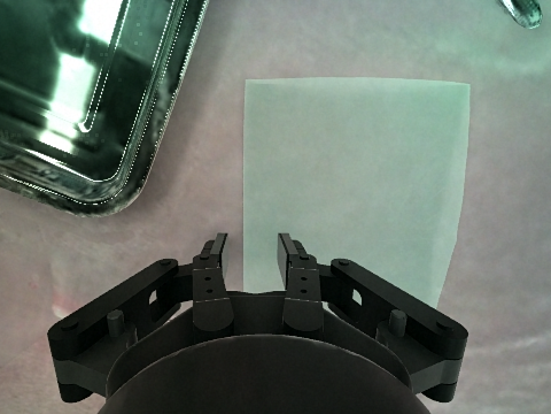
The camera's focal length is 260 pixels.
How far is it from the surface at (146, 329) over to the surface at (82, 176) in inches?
4.8 inches.
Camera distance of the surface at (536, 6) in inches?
6.8 inches.
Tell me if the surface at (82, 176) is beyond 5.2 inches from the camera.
Yes.
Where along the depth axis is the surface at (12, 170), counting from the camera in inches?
5.7 inches.
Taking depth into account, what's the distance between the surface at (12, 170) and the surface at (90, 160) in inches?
1.7 inches.
